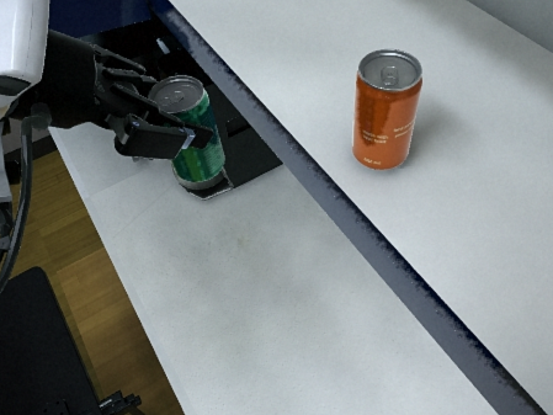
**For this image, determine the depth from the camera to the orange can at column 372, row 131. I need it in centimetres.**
42.3

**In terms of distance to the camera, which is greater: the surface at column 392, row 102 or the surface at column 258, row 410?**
surface at column 258, row 410

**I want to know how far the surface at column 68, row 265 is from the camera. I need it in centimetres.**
221.3

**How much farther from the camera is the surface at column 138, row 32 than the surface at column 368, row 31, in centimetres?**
58.0

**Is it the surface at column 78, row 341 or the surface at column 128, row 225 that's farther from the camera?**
surface at column 78, row 341

